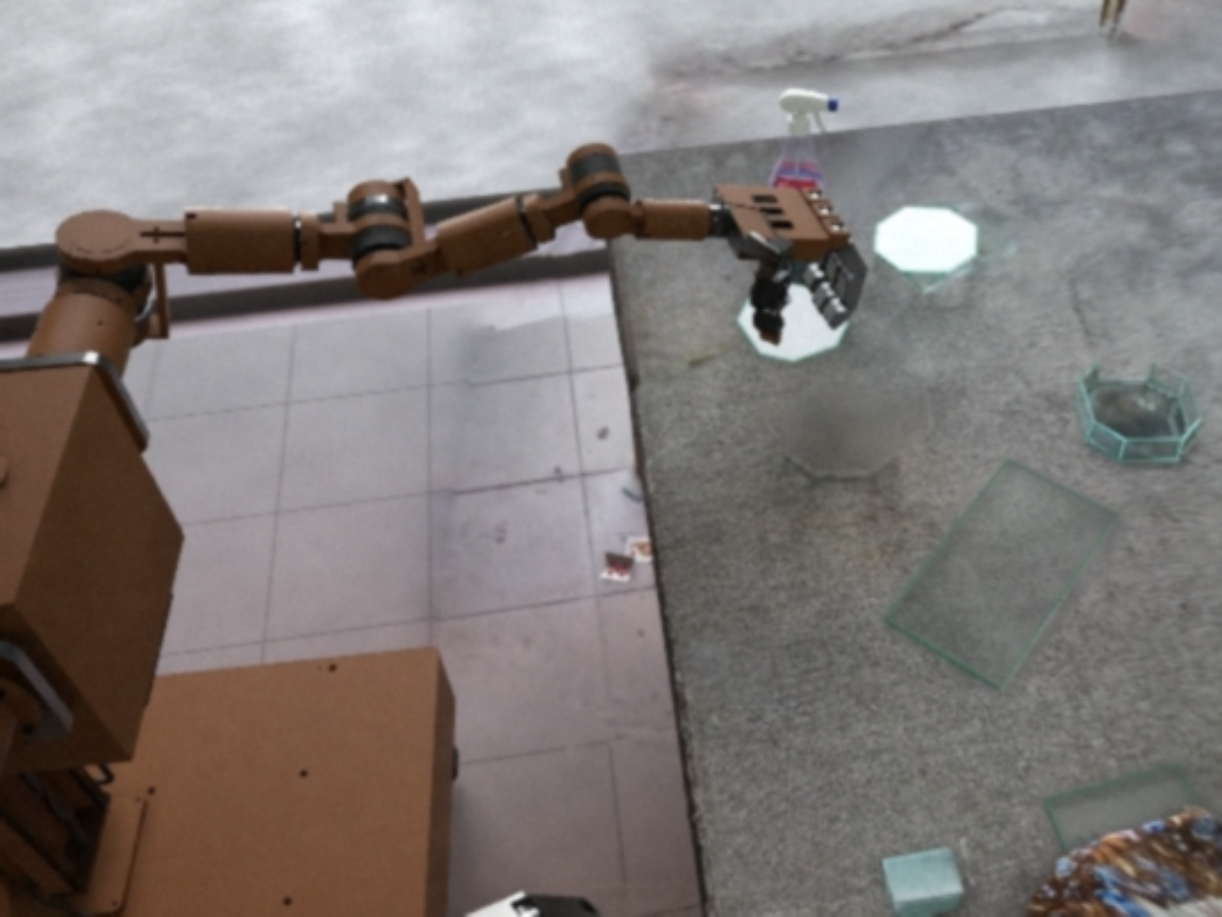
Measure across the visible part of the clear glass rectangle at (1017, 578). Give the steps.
True span ≈ 15.5 cm
Edge pixels: (949, 532), (1058, 606)
Span in pixels = √((1058 - 949)² + (606 - 532)²) = 132 px
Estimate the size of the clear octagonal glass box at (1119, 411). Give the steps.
True span ≈ 15.3 cm
Edge pixels: (1076, 411), (1199, 411)
Span in pixels = 1199 - 1076 = 123 px
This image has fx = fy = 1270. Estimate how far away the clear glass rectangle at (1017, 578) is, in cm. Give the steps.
Depth = focal length × true span / span in pixels = 1270 × 15.5 / 132 = 149.1 cm
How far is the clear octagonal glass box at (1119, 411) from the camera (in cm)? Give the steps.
Depth = focal length × true span / span in pixels = 1270 × 15.3 / 123 = 158.0 cm
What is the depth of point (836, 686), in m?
1.416
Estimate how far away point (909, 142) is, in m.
2.119
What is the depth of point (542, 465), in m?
2.664
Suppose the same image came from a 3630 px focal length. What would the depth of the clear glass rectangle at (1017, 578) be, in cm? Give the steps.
Depth = focal length × true span / span in pixels = 3630 × 15.5 / 132 = 426.2 cm
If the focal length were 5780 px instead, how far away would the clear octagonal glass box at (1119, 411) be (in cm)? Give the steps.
Depth = focal length × true span / span in pixels = 5780 × 15.3 / 123 = 719.0 cm
